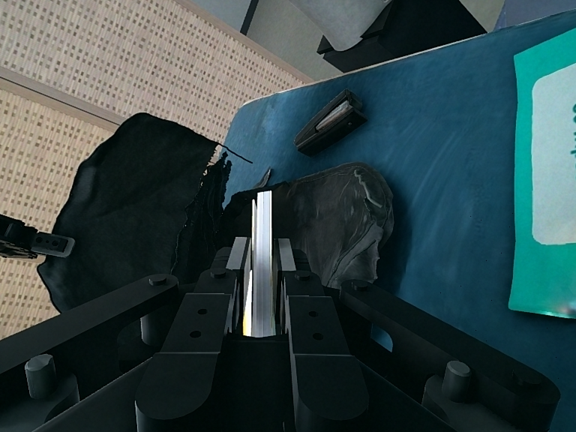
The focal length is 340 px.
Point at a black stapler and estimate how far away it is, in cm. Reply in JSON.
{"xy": [321, 127], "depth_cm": 50.5}
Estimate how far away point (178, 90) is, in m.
1.206
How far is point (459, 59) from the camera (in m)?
0.360
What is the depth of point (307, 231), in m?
0.465
